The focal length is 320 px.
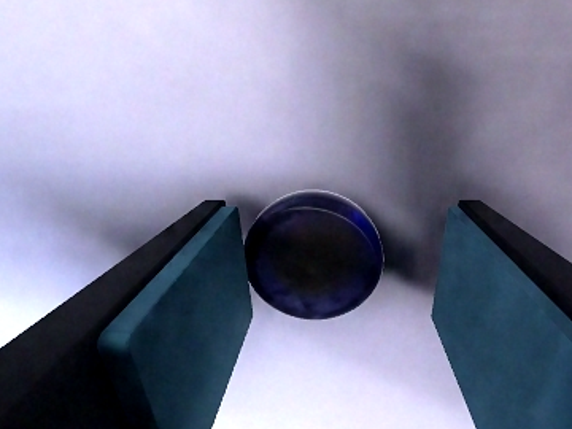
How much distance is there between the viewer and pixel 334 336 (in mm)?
87

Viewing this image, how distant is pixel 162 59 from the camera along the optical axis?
0.224 feet

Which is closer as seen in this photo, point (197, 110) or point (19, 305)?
point (197, 110)

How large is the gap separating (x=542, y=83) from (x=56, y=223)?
0.369ft

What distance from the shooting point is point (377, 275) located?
0.068 m

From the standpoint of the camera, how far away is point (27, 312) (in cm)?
9.9

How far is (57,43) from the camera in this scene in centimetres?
7.1

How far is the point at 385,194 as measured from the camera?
0.070m

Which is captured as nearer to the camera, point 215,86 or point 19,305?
point 215,86

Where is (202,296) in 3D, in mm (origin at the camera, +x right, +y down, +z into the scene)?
(-11, 13, 50)

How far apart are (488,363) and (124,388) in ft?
0.154

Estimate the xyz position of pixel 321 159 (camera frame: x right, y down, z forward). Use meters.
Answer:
(0.009, -0.012, 0.070)

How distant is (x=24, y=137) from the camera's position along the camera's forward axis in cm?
7.9

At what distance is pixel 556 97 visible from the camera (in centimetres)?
5.7

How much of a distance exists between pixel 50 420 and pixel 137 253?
0.023 m

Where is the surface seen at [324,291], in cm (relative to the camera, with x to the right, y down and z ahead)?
(1.0, 1.8, 7.1)

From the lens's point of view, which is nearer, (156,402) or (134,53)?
(156,402)

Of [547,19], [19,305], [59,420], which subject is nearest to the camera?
[59,420]

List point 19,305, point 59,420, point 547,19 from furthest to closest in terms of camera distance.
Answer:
point 19,305
point 547,19
point 59,420

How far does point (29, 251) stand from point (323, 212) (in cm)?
7.7

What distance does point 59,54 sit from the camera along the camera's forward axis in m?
0.072

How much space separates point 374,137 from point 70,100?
0.063m
